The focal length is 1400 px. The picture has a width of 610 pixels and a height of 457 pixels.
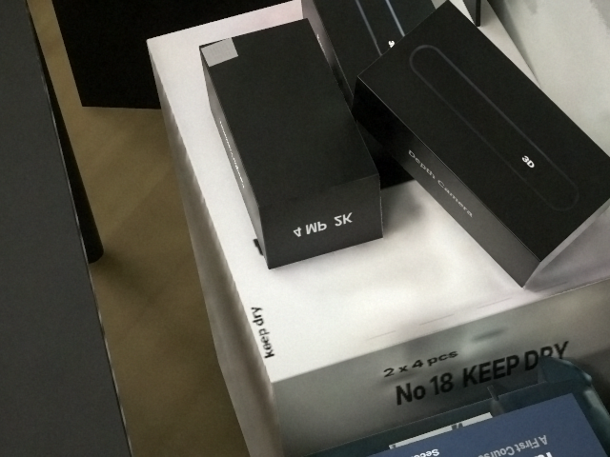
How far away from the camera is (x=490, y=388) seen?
115.1 centimetres

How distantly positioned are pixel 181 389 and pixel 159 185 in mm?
353

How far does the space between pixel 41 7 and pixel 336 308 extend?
128.4 cm

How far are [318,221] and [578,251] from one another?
0.214 metres

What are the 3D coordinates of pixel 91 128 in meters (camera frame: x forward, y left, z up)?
(2.055, 0.313, 0.148)

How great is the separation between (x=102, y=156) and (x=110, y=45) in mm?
160

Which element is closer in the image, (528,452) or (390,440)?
(528,452)

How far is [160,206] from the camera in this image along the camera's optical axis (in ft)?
6.372

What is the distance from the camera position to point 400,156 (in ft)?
3.704

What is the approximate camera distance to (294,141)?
113.4 centimetres

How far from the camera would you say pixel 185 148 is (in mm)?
1253

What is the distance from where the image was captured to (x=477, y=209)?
3.520 ft

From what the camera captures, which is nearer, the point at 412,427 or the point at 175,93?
the point at 412,427

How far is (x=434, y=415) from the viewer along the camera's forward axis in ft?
3.889

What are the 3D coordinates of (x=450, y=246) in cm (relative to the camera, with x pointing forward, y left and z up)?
(115.2, -12.0, -1.5)

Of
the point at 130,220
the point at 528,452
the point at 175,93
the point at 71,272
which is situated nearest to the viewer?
the point at 71,272

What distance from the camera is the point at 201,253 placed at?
1.461 meters

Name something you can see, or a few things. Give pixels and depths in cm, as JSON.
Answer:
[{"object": "black box", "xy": [292, 117], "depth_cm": 115.2}]
